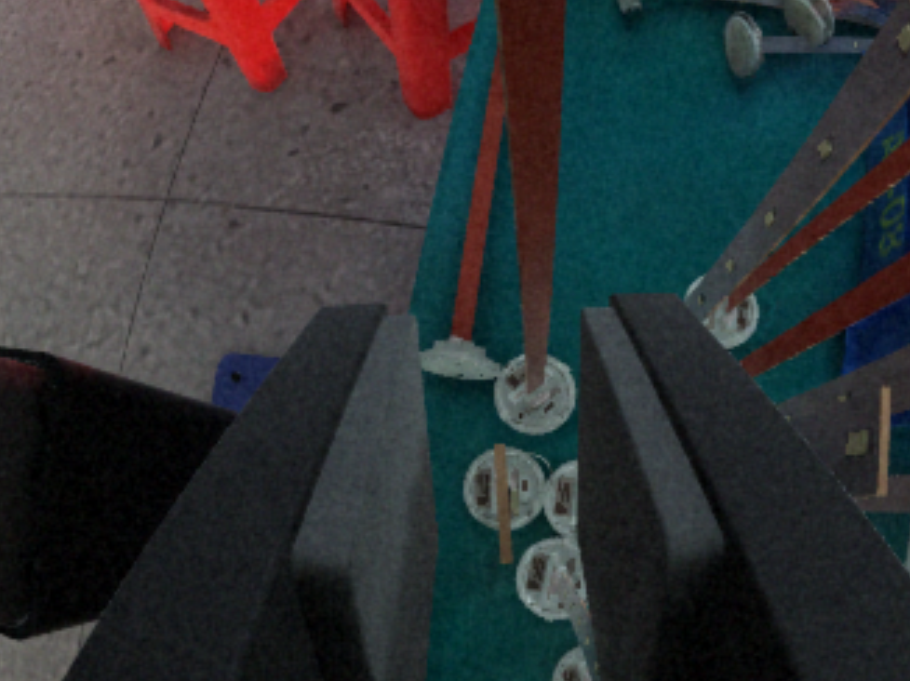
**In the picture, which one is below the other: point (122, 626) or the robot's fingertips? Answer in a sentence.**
In the picture, point (122, 626) is below the robot's fingertips.

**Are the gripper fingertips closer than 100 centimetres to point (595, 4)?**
yep

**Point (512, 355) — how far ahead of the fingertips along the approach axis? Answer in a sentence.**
Depth-wise, along the approach, point (512, 355) lies in front of the fingers by 26.8 centimetres.

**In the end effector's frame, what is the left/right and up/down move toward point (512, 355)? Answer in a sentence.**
In the end effector's frame, pointing the fingers straight at point (512, 355) calls for a shift of 1.0 centimetres to the right and 10.4 centimetres down.

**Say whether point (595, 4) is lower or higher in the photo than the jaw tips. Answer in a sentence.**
Point (595, 4) is higher in the photo.

